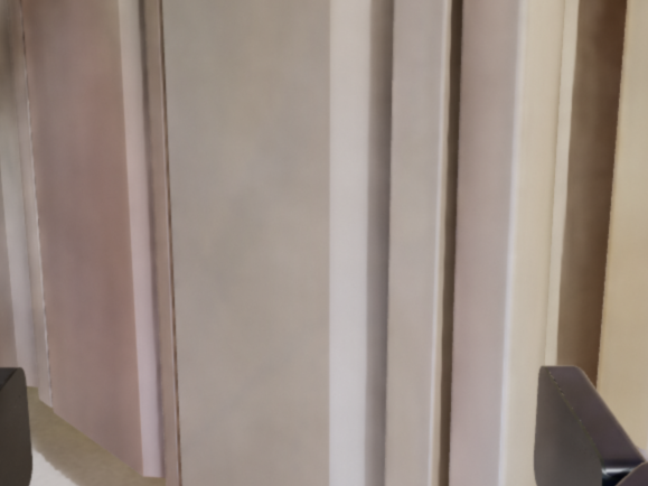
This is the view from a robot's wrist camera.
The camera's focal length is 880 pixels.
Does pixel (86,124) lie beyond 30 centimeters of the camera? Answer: Yep.
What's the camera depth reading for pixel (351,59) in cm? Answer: 28.3 centimeters.
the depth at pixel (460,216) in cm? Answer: 25.5 centimeters.
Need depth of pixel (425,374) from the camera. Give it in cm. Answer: 27.6 centimeters.
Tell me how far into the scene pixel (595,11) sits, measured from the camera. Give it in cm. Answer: 25.4 centimeters.
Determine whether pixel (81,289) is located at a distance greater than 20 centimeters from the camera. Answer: Yep.
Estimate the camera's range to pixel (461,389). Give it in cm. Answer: 26.6 centimeters.
